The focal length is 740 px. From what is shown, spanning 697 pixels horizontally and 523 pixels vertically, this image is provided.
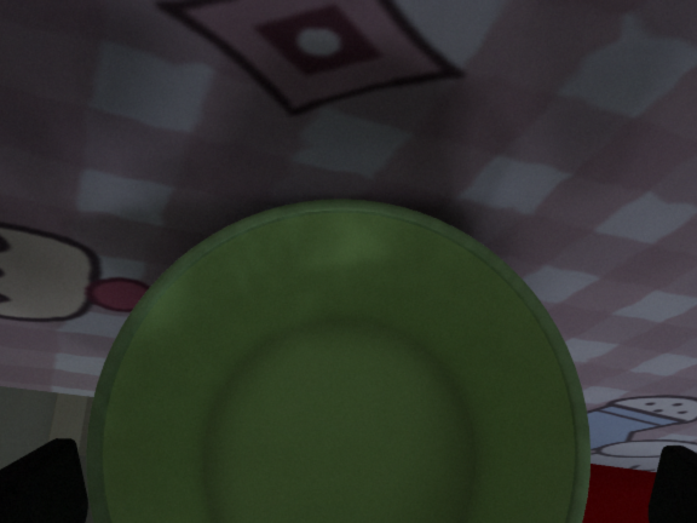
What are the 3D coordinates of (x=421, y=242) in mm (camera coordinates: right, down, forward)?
(11, -3, 111)

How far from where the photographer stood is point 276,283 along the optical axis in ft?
0.41

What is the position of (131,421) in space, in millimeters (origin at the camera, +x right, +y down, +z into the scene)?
(-31, 23, 105)

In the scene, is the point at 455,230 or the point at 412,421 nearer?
the point at 455,230

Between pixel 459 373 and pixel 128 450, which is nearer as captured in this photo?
pixel 128 450

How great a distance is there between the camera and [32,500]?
0.10 metres

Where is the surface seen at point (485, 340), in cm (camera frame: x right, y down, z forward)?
(2.2, 1.3, 11.9)

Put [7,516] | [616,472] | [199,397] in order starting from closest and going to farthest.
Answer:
[7,516], [199,397], [616,472]

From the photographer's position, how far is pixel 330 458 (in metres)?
0.13

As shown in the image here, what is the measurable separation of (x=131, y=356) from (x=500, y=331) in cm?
5.4

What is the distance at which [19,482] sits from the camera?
0.305ft

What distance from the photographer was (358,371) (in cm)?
13.9

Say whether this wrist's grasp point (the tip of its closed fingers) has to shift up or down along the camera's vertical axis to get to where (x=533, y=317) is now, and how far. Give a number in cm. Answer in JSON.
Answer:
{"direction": "up", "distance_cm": 2.4}

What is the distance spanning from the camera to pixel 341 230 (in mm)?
112

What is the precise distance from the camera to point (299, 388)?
13.8 cm

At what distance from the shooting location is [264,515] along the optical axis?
5.15 inches

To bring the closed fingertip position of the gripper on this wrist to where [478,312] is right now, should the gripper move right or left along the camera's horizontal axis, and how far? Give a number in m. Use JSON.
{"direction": "right", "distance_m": 0.017}

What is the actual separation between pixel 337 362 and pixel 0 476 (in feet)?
0.20

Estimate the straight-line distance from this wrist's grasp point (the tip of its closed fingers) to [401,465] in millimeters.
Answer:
23

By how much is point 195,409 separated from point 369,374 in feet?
0.11

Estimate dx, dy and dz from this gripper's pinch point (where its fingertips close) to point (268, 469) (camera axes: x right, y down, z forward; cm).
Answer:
(-1.8, 0.5, 2.1)

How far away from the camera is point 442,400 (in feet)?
0.45

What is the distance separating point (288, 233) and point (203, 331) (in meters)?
0.02

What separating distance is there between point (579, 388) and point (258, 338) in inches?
2.41

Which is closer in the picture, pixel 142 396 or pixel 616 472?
pixel 142 396

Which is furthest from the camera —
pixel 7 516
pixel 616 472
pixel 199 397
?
pixel 616 472
